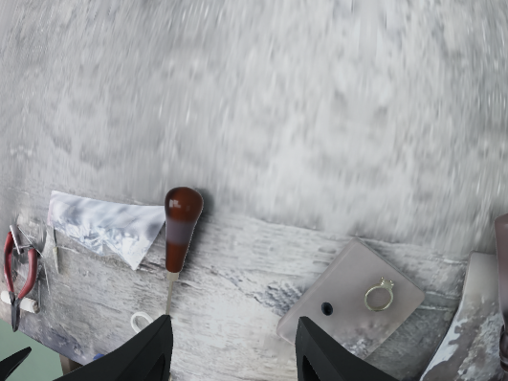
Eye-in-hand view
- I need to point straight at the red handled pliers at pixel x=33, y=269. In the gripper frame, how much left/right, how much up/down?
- Left: 19.1cm / down: 6.1cm
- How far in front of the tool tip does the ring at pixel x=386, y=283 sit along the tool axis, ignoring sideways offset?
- 4.5cm
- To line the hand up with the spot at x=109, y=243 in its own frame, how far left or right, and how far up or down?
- Left: 9.7cm / down: 2.3cm
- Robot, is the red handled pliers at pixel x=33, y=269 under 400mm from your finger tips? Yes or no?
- Yes
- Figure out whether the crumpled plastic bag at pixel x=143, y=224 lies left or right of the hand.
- Left
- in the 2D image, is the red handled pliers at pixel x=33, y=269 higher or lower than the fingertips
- Higher
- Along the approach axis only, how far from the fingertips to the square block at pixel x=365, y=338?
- 4.4cm
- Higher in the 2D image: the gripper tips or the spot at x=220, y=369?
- The gripper tips
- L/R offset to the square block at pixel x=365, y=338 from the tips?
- Right: 8.2cm
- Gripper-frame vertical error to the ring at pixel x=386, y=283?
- Down: 1.2cm
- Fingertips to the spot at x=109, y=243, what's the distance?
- 14.7cm
